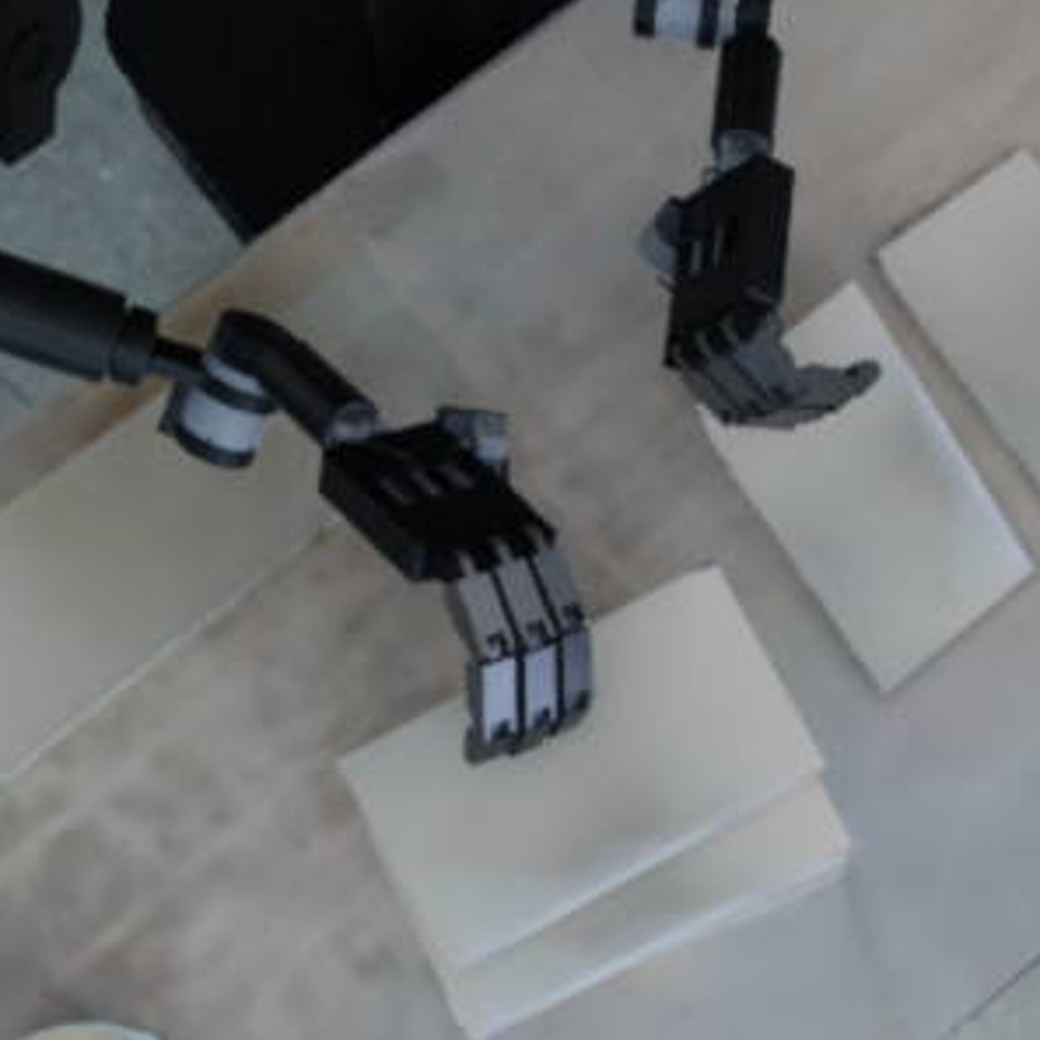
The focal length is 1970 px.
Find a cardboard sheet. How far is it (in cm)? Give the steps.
Pixel: (642, 758)
Endpoints: (396, 868), (769, 664)
Span in the image = sqrt((769 - 396)^2 + (868 - 664)^2) = 425 px
Physical span ≈ 30.9 cm
Distance = focal length * physical span / span in the image = 1970 * 30.9 / 425 = 143.2 cm
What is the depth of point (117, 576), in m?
1.646
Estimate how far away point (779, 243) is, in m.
1.488
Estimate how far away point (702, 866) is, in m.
1.440
